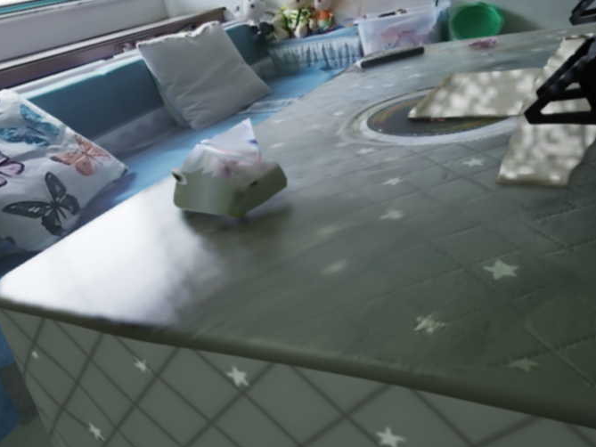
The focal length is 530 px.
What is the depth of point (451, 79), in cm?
95.7
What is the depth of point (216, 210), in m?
0.615
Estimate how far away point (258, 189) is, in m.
0.605
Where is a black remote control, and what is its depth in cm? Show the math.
Location: (374, 60)
Opposite edges: (358, 64), (423, 48)
Size in the image = √((423 − 358)² + (64 − 48)²) = 67 px
Real size ≈ 15.7 cm
Distance = focal length × real size ÷ size in the image = 530 × 15.7 ÷ 67 = 124.2 cm
